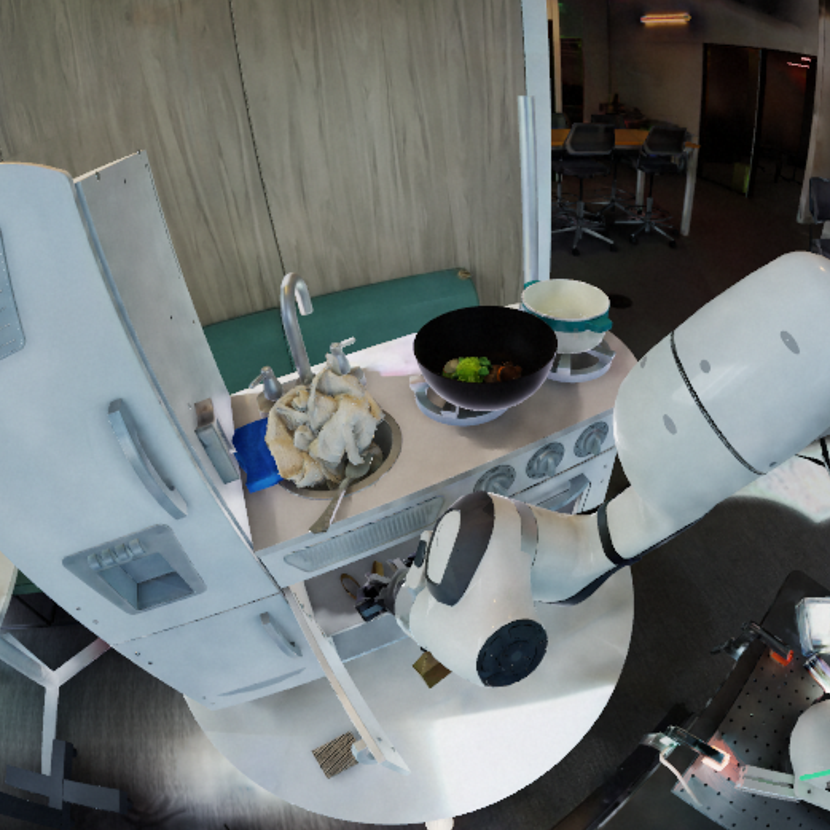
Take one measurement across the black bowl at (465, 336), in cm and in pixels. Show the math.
Actual size ~ 16.5 cm
Edge pixels: (415, 358), (554, 358)
Size in pixels = 554 - 415 = 139 px
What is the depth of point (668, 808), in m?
0.40
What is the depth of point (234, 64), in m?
1.15
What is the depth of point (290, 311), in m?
0.55
